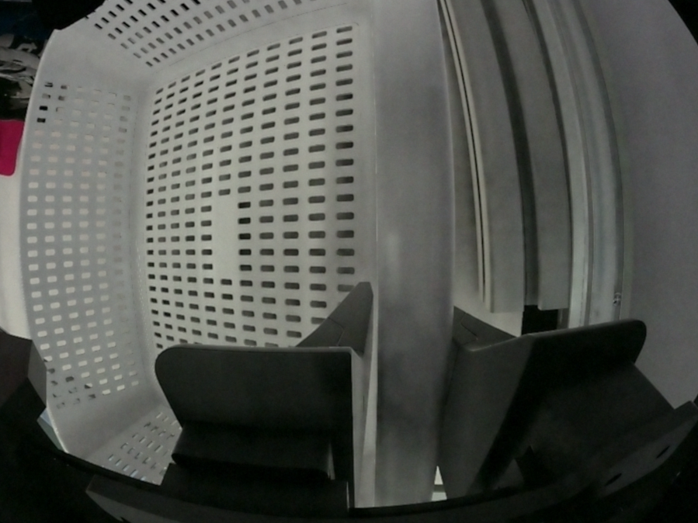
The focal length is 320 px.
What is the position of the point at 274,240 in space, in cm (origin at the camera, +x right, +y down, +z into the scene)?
(-4.2, -1.2, 17.9)

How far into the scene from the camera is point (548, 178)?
119 millimetres

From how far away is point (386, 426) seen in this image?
0.203ft

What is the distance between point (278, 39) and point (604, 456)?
23.2cm

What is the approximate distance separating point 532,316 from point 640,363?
10.2cm

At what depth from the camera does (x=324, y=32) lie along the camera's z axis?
0.536ft

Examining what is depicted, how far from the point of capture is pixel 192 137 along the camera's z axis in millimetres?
195

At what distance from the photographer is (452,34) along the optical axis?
0.144 m

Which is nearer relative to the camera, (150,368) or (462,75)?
(462,75)

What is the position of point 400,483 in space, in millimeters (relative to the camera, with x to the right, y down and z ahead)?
(12, 52, 62)

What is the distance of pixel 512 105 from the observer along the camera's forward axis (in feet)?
0.428

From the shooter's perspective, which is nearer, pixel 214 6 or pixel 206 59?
pixel 214 6

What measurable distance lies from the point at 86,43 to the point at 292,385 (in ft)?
0.907

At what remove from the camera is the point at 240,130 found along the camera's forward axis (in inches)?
7.16

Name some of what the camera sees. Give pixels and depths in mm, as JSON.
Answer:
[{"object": "white plastic basket", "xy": [421, 291], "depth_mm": 57}, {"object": "aluminium clothes rack", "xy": [529, 246], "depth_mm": 135}]

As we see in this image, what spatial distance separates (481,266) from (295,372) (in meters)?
0.138

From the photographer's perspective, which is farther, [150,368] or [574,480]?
[150,368]

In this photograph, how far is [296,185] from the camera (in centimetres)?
19.2
